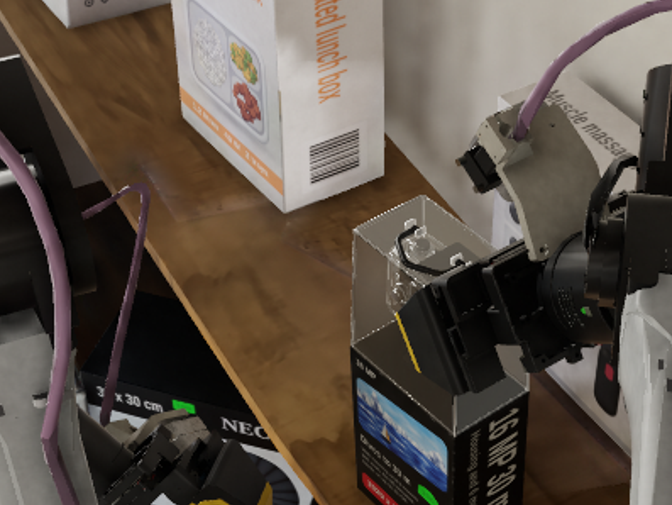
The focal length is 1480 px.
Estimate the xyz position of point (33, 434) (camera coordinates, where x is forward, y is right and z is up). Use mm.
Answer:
(662, -134, -81)

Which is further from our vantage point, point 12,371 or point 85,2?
point 85,2

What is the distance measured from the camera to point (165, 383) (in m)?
1.373

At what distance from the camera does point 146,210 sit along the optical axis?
96.8 centimetres

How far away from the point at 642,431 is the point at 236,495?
15.59 inches

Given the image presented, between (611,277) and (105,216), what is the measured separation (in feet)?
4.310

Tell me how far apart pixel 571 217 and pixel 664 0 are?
0.394 feet

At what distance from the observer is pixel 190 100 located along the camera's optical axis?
1.332 metres

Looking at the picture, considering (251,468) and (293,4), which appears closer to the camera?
(251,468)

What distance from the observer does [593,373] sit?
1.029m

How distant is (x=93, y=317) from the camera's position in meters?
1.716

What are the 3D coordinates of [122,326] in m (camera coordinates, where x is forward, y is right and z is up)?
(1.002, -0.142, -0.050)

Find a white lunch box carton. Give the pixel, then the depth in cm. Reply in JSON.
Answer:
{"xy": [273, 11], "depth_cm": 112.4}

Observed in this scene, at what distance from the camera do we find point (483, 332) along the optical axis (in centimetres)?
74.7

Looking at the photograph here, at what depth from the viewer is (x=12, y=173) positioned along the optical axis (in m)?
0.633

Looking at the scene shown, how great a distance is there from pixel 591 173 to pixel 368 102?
0.495 m

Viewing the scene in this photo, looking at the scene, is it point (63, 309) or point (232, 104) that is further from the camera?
point (232, 104)

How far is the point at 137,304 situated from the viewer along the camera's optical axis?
1454 millimetres
